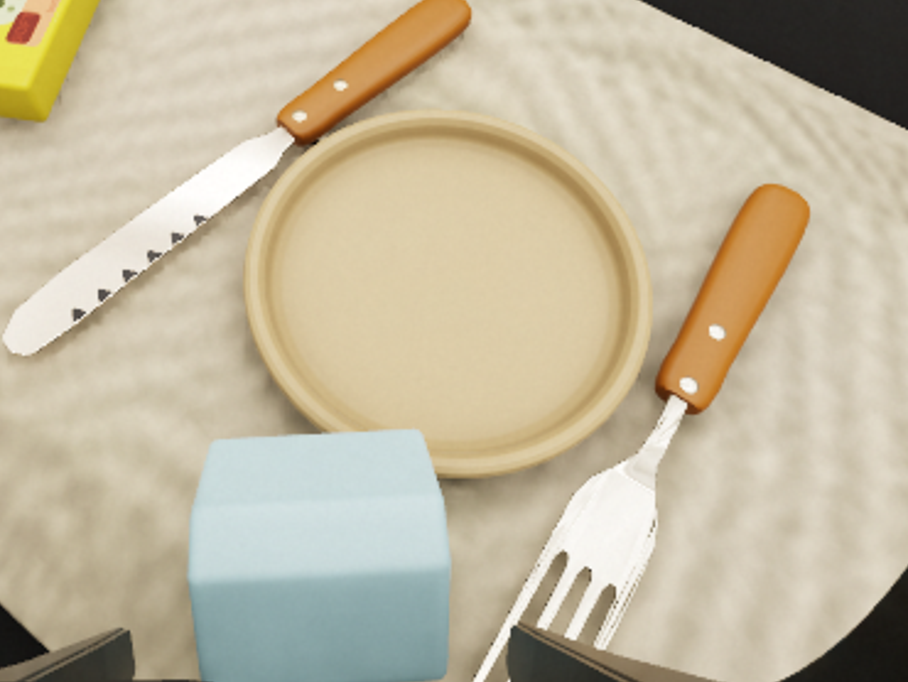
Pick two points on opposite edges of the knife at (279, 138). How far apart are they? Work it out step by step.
Real size ≈ 20.3 cm
Edge pixels: (5, 345), (464, 0)
Size in pixels = √((464 - 5)² + (345 - 0)²) = 574 px
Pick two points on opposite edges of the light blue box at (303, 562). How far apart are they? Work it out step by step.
Real size ≈ 4.5 cm
Edge pixels: (189, 569), (448, 554)
Size in pixels = √((448 - 189)² + (569 - 554)²) = 259 px
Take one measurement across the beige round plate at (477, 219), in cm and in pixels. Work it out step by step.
Real size ≈ 12.3 cm
Edge pixels: (257, 214), (642, 365)
Size in pixels = √((642 - 257)² + (365 - 214)²) = 414 px
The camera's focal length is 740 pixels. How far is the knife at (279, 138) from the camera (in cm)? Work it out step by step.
Distance = focal length × real size / size in pixels = 740 × 20.3 / 574 = 26.2 cm
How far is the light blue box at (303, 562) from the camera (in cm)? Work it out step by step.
Distance = focal length × real size / size in pixels = 740 × 4.5 / 259 = 12.9 cm
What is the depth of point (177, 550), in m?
0.20
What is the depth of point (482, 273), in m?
0.24
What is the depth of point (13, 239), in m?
0.24
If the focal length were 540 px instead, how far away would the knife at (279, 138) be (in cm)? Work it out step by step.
Distance = focal length × real size / size in pixels = 540 × 20.3 / 574 = 19.1 cm
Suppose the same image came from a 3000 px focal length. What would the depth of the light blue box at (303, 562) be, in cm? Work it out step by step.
Distance = focal length × real size / size in pixels = 3000 × 4.5 / 259 = 52.1 cm
